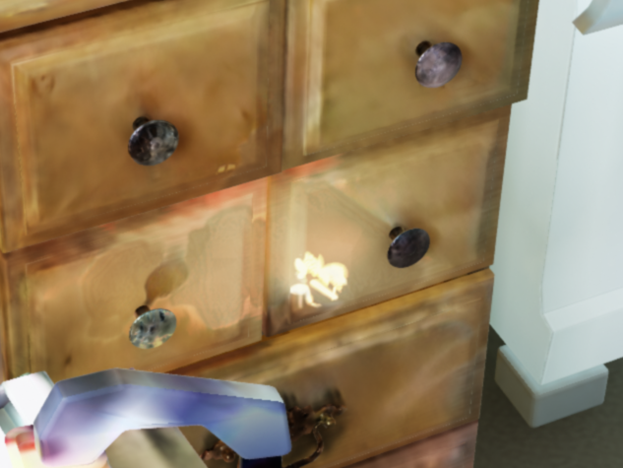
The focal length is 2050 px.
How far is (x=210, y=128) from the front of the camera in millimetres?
1192

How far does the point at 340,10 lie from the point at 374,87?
0.068 metres

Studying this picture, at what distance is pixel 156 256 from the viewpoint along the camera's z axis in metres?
1.255

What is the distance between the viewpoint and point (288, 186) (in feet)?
4.197

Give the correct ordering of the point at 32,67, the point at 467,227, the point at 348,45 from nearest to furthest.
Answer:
the point at 32,67 < the point at 348,45 < the point at 467,227

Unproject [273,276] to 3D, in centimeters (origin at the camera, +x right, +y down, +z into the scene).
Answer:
(-2.5, 2.7, 132.6)

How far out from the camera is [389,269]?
1.360 metres

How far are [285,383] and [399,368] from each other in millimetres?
91

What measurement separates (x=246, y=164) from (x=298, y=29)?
0.298 ft

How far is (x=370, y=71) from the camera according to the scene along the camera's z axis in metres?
1.221

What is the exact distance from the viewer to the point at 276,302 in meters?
1.342

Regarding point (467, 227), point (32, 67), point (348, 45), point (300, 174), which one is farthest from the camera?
point (467, 227)

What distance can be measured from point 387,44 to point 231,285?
0.635ft

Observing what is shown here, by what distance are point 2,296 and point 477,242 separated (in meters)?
0.338

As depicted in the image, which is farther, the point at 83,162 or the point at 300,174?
the point at 300,174

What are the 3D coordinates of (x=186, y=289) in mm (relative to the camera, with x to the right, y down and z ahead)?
(-78, 35, 1284)

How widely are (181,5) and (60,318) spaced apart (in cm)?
22.6

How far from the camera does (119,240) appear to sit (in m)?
1.235

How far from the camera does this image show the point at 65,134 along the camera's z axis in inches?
45.11

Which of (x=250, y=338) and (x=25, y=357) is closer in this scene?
(x=25, y=357)

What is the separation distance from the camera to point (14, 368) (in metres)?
1.269

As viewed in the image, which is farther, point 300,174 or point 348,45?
point 300,174

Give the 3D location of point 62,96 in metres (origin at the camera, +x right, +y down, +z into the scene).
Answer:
(-0.137, -0.076, 1.128)
